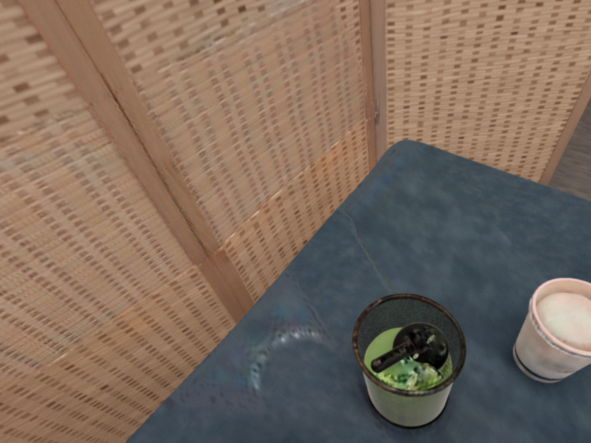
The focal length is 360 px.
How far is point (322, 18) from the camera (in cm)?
59.2
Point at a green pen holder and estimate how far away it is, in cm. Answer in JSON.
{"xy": [395, 405], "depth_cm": 30.2}
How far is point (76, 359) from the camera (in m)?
0.593
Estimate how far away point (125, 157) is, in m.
0.442
